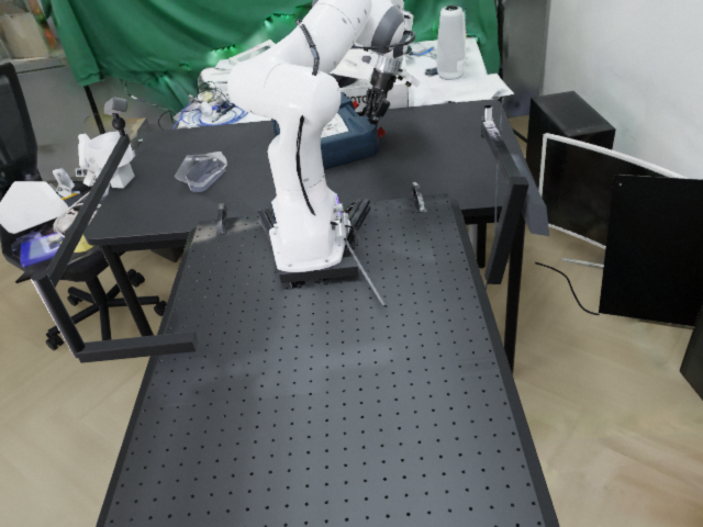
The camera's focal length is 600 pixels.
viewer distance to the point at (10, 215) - 2.17 m
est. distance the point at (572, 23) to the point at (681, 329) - 1.66 m
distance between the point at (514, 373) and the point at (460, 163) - 0.78 m
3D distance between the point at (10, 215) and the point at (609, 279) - 2.17 m
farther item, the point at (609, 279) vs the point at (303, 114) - the point at (609, 279)
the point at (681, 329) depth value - 2.18 m
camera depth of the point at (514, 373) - 2.10 m
